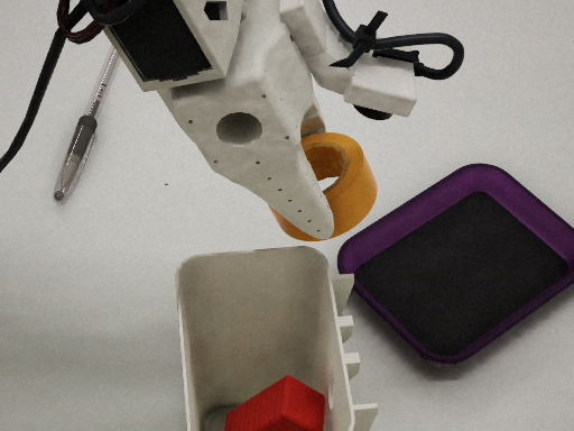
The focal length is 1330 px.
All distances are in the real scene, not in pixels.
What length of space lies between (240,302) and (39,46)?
273mm

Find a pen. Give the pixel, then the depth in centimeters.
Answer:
[92, 115], 70.9 centimeters

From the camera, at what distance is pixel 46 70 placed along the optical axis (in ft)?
1.36

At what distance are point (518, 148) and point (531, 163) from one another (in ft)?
0.04

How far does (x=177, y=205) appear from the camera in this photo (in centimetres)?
68.2

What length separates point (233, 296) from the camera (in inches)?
21.49

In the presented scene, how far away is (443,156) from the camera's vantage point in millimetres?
706

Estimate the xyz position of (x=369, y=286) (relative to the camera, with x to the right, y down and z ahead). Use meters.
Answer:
(0.040, 0.034, 0.644)

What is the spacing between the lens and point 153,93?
733mm

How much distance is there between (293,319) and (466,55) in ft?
0.84

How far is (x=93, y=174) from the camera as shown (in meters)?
0.69

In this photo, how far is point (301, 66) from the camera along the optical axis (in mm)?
432

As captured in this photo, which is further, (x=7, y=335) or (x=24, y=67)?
(x=24, y=67)

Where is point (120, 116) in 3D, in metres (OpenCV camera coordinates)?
(-0.090, -0.054, 0.722)

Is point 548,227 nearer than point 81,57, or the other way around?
point 548,227

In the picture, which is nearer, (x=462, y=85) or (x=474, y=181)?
(x=474, y=181)

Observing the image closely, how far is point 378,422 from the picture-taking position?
1.979 feet

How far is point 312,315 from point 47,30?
0.29m
